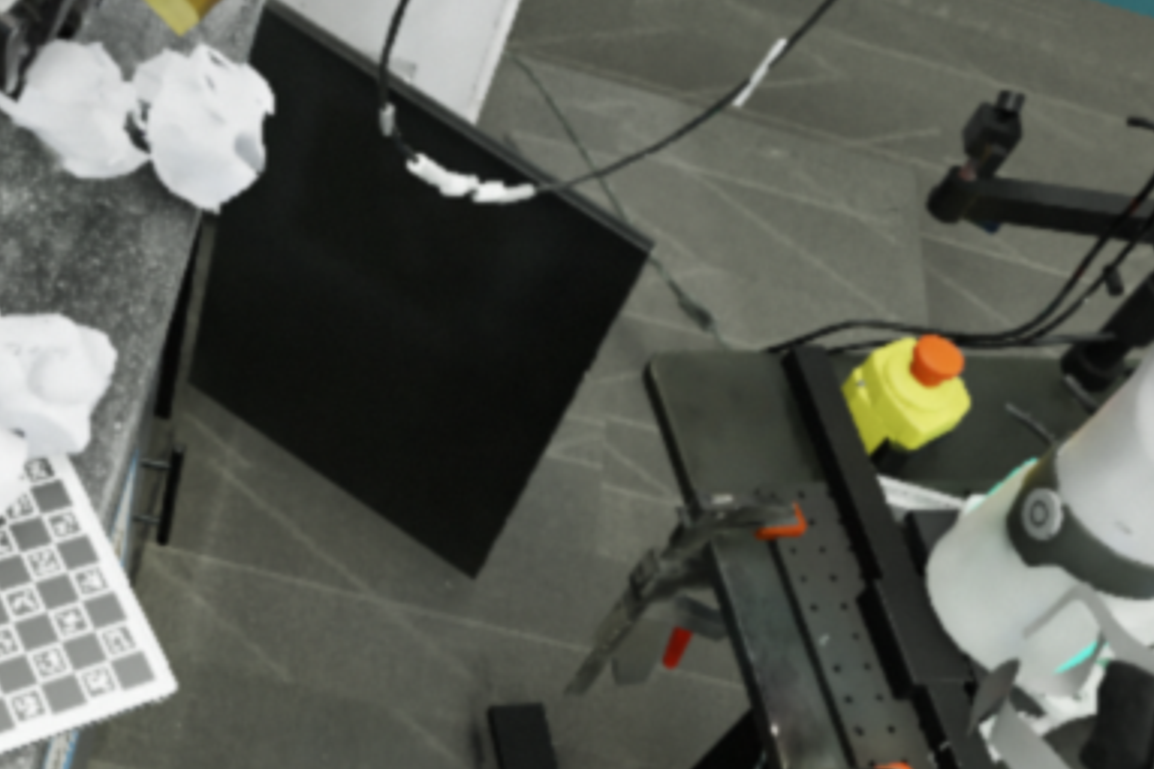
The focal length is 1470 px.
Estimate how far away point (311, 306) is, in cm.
167.0
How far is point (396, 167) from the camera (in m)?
1.462
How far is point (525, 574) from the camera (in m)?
1.984
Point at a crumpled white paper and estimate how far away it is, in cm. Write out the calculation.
Location: (61, 116)
Edges: (12, 120), (77, 42)
Size in the image = √((77 - 12)² + (120 - 42)²) = 102 px
Real size ≈ 6.0 cm
Depth = focal length × real size / size in the image = 1470 × 6.0 / 102 = 86.5 cm
